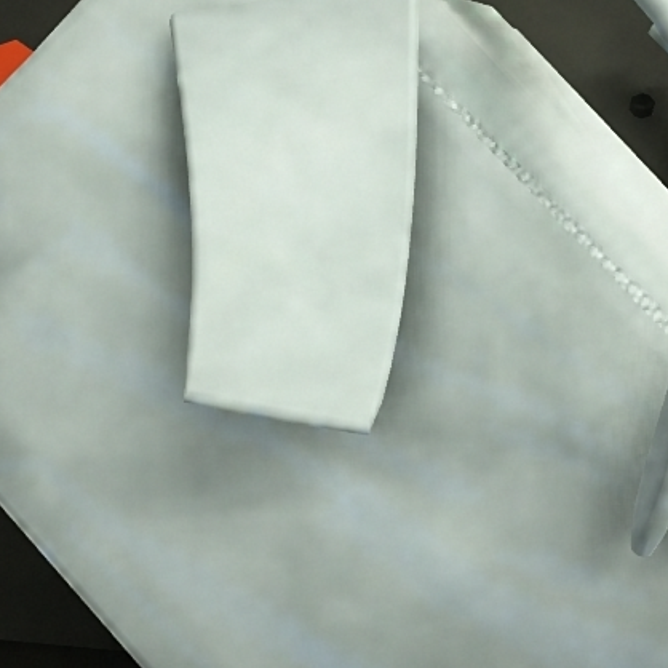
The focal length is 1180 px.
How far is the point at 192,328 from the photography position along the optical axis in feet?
0.384

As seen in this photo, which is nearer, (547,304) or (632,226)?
(547,304)

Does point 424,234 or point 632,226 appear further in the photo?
point 632,226

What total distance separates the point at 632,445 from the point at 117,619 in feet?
0.242

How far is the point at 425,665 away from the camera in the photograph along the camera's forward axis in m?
0.148

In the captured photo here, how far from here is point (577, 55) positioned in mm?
238

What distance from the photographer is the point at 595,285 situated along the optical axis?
0.134m

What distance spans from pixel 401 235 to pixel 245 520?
4.7 cm

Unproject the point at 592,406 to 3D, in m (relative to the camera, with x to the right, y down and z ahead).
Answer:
(0.029, 0.008, 0.133)

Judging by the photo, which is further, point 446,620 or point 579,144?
point 579,144

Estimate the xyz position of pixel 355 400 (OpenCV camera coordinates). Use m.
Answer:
(0.002, 0.006, 0.115)

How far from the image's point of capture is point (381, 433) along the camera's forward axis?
0.142m

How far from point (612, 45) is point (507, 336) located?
0.410 ft

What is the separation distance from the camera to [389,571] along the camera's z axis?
0.146 metres

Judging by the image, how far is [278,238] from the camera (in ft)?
0.404

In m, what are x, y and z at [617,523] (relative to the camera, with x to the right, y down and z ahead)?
(0.032, 0.021, 0.135)

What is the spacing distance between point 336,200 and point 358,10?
0.085 feet

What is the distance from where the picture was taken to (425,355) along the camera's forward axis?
13.7cm

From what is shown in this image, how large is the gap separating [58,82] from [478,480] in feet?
0.231

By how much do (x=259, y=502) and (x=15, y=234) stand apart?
46 mm

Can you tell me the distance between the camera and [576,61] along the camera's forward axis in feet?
0.781
